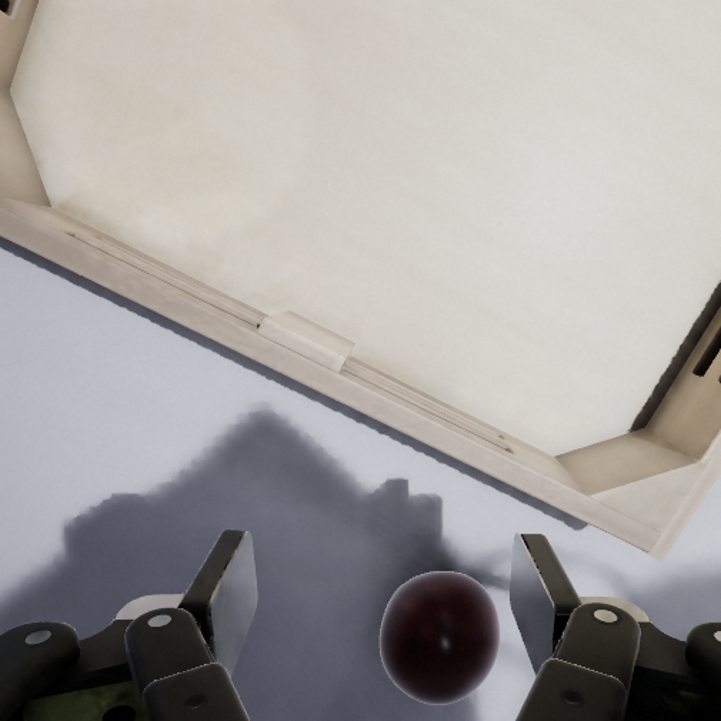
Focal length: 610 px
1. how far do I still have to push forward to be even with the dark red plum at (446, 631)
Approximately 0.055 meters.
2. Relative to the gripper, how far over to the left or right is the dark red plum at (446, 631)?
Right 0.024 meters.
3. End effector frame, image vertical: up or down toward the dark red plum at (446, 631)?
Down.
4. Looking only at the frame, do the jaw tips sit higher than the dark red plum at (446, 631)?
Yes.
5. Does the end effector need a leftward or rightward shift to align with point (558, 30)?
Right.
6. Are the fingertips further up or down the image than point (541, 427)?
Down.
